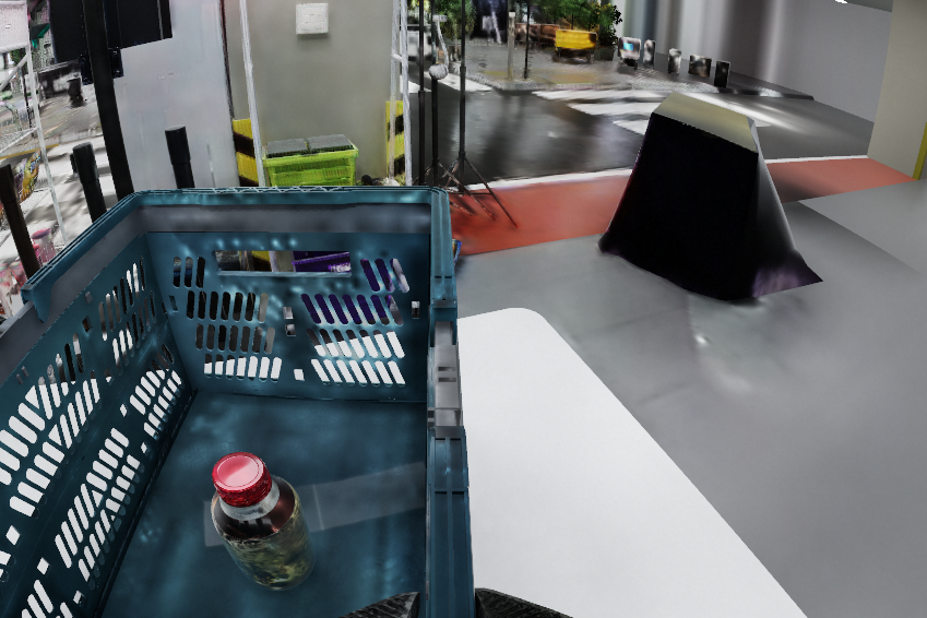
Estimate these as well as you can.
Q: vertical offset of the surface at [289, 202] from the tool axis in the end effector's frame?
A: up 7.4 inches
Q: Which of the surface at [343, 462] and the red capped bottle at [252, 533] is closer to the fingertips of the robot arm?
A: the red capped bottle at [252, 533]
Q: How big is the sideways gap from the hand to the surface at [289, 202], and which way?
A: left 4.8 inches
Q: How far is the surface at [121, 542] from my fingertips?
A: 14.7 inches
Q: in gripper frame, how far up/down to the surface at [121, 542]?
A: down 4.8 inches
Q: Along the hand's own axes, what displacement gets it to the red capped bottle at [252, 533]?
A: left 4.8 inches, down 2.1 inches, forward 5.8 inches
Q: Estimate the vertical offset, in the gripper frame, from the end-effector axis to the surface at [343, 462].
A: down 2.1 inches
